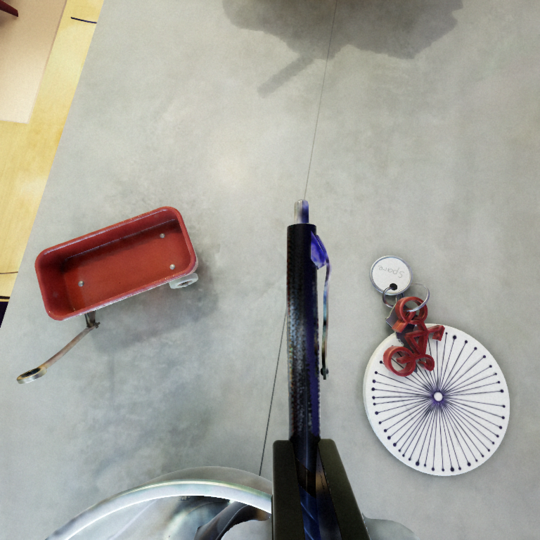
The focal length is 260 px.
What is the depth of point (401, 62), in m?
0.235
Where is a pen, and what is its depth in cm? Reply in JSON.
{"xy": [303, 283], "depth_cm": 8.8}
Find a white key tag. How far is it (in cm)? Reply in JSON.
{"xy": [385, 271], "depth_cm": 20.4}
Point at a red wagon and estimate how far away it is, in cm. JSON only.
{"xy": [145, 253], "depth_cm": 18.6}
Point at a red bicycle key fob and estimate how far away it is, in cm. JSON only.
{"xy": [402, 320], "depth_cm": 18.6}
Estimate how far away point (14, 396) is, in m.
0.197
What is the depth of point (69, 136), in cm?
22.8
